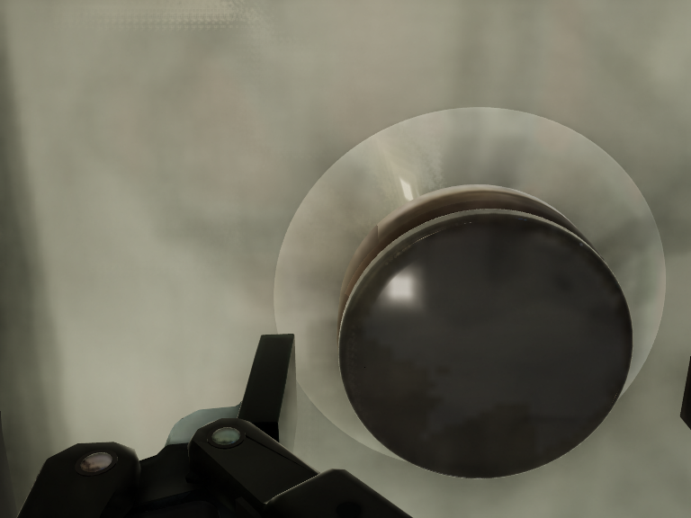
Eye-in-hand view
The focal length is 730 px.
Input: how far away is the burner cap at [437, 325] from the camera in this shot
Tell me briefly.
Output: Around 6.4 in.
Input: Of the two, the point at [102, 428] and the point at [212, 500], which is closest to the camera? Answer in a sentence.
Output: That would be the point at [212, 500].
Input: need distance the point at [398, 157] to the burner cap at [437, 325]
Tell me briefly.
Output: 1.7 in
